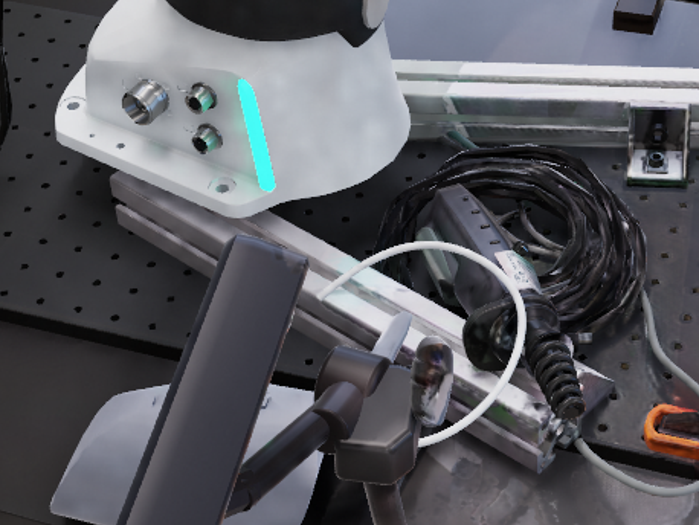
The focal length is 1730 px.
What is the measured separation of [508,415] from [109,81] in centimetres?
33.1

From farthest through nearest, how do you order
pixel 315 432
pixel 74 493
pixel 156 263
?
pixel 156 263
pixel 74 493
pixel 315 432

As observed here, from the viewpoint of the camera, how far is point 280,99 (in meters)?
1.005

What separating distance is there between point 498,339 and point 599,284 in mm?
144

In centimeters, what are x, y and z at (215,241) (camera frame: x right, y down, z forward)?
(-8.0, -1.2, 104.9)

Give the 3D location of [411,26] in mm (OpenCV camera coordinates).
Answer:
(46, -176, 1296)

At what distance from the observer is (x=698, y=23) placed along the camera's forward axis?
1277mm

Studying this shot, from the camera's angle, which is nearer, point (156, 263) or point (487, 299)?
point (487, 299)

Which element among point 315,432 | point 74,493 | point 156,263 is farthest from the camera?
point 156,263

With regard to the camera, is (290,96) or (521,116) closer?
(290,96)

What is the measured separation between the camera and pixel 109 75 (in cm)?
106.4

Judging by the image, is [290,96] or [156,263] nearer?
[290,96]

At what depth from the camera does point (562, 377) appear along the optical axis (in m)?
0.878

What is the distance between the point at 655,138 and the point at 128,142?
0.340 meters

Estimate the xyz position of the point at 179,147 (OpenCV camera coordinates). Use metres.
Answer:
(-0.104, -0.070, 1.067)

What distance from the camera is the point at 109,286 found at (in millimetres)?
1082

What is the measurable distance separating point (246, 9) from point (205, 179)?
122 mm

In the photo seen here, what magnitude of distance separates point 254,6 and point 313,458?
0.859 feet

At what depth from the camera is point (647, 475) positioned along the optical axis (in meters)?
0.955

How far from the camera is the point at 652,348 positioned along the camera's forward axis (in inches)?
39.03

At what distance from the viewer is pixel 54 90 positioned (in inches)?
48.83

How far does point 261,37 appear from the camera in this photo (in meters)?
0.984
